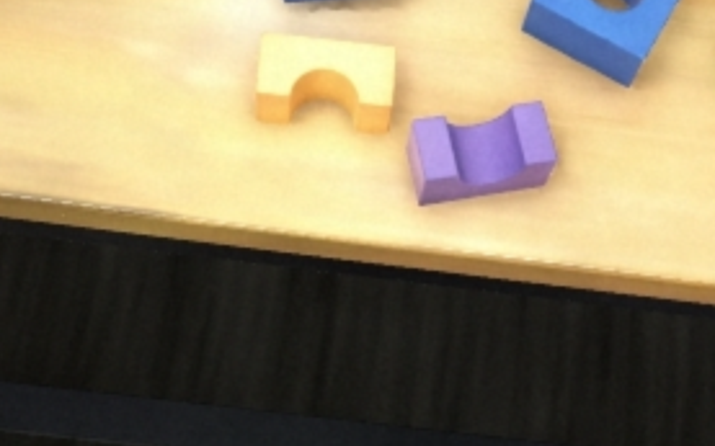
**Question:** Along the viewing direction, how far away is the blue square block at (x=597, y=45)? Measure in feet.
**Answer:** 2.5 ft

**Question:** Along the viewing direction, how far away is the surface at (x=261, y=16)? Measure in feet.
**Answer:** 2.6 ft

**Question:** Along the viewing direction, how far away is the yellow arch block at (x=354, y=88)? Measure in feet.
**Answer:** 2.4 ft

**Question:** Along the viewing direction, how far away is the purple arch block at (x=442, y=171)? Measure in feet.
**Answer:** 2.3 ft

